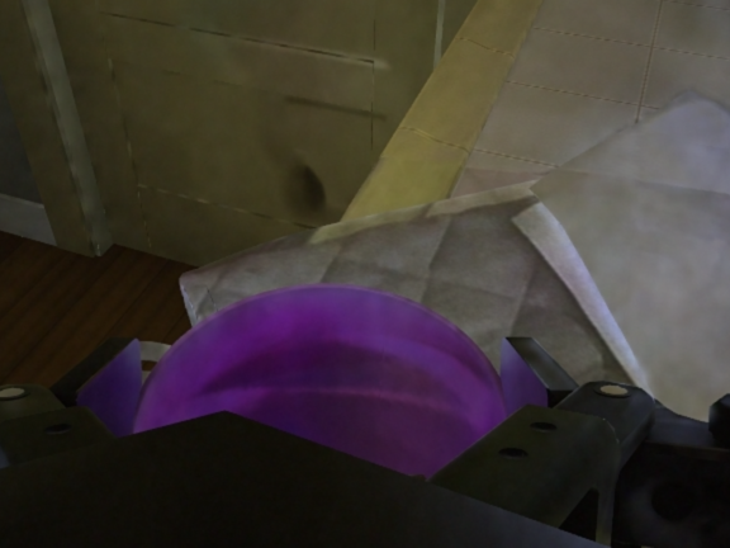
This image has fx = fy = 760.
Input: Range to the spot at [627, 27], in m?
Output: It's about 0.716 meters away.
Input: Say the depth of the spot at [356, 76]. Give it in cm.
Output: Estimated at 133.3 centimeters.
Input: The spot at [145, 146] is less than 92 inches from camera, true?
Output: yep
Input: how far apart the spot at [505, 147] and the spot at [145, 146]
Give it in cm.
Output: Roughly 123.3 centimeters.
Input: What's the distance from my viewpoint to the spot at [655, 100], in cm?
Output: Depth: 61.6 centimeters.
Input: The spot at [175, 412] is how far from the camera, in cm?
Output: The camera is 16.9 centimeters from the spot at [175, 412].
